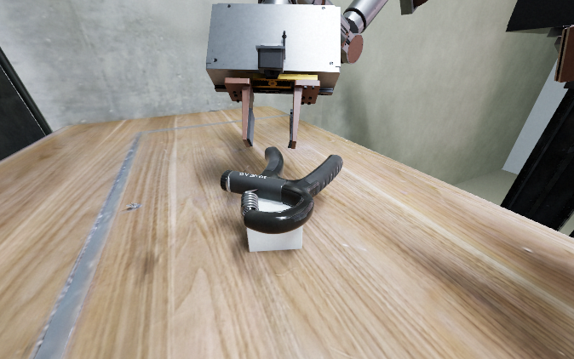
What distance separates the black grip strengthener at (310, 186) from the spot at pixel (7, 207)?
423 millimetres
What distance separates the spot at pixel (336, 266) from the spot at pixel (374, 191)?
154 millimetres
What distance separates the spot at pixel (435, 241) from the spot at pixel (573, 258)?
117 millimetres
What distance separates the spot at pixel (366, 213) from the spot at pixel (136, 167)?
413 millimetres
